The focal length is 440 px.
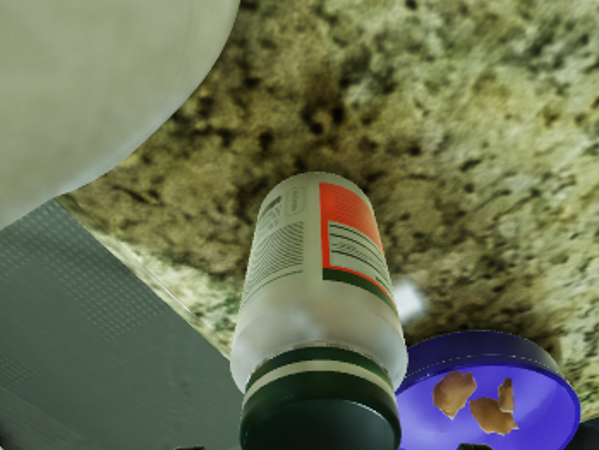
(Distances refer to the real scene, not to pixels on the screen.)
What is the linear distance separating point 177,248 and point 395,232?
0.10 meters

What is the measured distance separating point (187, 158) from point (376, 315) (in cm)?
10.5

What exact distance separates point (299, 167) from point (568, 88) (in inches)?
4.09

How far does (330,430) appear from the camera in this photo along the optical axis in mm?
100

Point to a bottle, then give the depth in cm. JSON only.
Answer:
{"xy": [325, 285], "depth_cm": 11.6}

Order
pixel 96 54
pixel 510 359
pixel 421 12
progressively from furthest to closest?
pixel 510 359
pixel 421 12
pixel 96 54

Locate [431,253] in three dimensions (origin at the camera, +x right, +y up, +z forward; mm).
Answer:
(61, -14, 200)

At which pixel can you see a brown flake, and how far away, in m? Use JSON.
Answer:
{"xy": [447, 399], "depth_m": 0.223}

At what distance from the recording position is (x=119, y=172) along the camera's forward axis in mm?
184

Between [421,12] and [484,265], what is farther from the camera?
[484,265]

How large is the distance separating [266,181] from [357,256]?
66mm

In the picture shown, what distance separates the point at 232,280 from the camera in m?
0.21

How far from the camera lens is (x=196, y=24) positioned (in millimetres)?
80

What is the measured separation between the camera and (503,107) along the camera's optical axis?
6.55 inches

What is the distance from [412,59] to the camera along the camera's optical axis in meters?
0.16

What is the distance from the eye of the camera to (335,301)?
111 mm

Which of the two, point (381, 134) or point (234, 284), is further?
point (234, 284)

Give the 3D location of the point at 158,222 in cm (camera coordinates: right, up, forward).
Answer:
(-6.1, 0.0, 19.5)

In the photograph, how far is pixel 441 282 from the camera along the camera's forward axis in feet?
0.69
